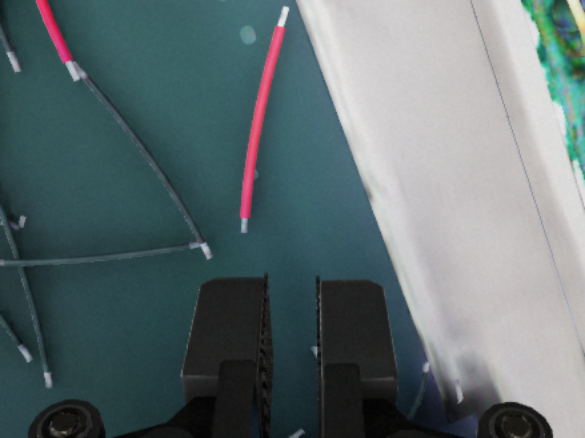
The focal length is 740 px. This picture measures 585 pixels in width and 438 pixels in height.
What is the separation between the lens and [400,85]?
0.17 metres

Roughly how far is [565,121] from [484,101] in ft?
0.08

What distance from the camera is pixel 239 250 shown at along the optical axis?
170mm

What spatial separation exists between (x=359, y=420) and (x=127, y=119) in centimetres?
10.7

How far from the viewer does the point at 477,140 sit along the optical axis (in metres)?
0.18

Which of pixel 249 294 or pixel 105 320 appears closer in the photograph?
pixel 249 294

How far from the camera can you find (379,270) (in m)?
0.17

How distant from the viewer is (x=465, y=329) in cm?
18.4

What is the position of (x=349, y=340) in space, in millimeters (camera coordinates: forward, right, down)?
(86, 7, 14)

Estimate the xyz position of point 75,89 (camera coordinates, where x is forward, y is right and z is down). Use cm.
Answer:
(16.3, -4.8, -2.8)

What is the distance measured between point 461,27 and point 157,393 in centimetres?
11.2

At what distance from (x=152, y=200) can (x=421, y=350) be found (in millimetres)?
72

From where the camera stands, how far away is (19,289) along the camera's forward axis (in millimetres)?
169

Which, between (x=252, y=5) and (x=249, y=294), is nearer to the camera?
(x=249, y=294)

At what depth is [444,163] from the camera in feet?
0.58

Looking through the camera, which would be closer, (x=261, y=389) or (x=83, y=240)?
(x=261, y=389)

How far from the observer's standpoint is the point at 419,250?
18.1cm
